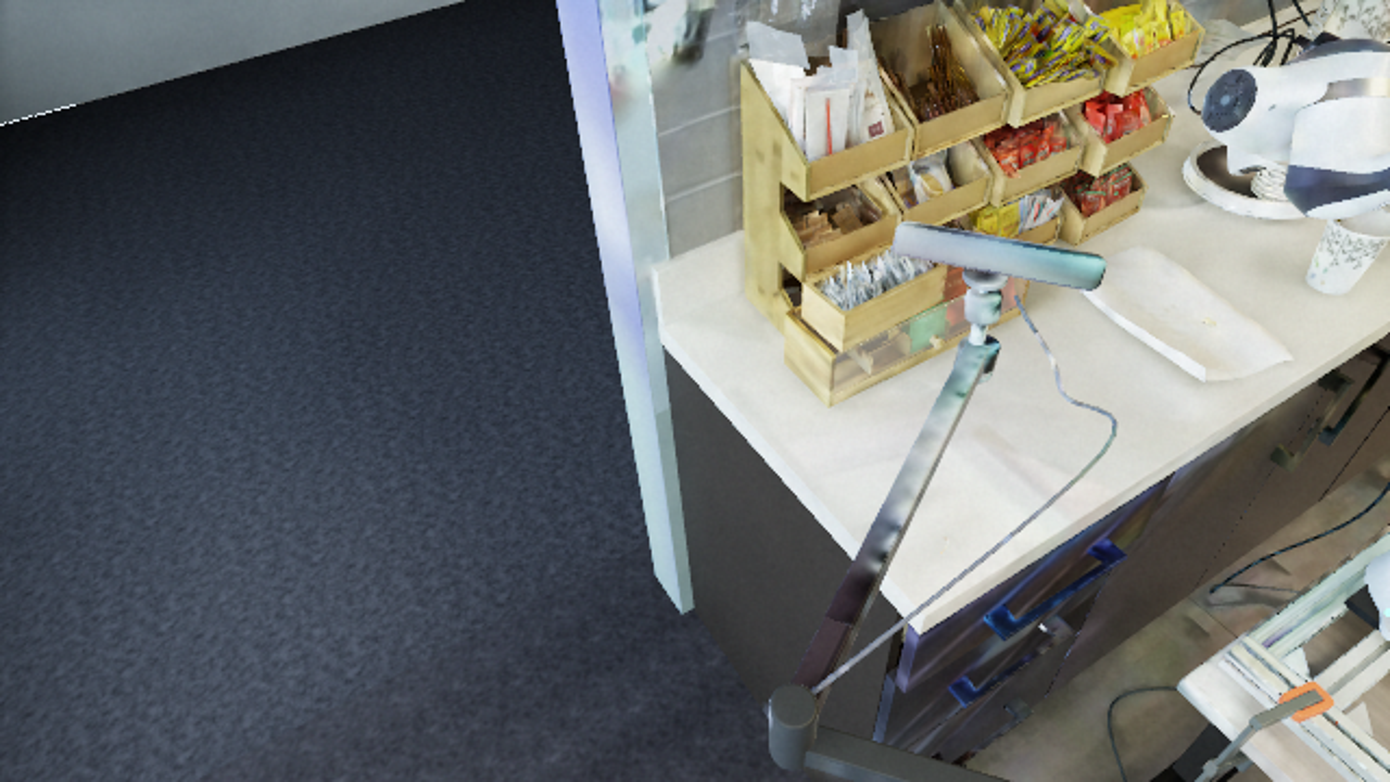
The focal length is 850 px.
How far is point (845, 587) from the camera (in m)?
0.621
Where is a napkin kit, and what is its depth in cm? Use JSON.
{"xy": [826, 120], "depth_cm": 101.6}
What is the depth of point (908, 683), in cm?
106.8
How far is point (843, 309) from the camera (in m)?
1.084
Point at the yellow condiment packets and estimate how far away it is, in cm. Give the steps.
Position in the image: (1050, 31)
Edge pixels: (997, 49), (1109, 33)
Size in pixels = sqrt((1109 - 997)**2 + (49 - 33)**2) = 113 px
Physical size ~ 15.1 cm
Distance = focal length * physical size / size in pixels = 850 * 15.1 / 113 = 113.6 cm
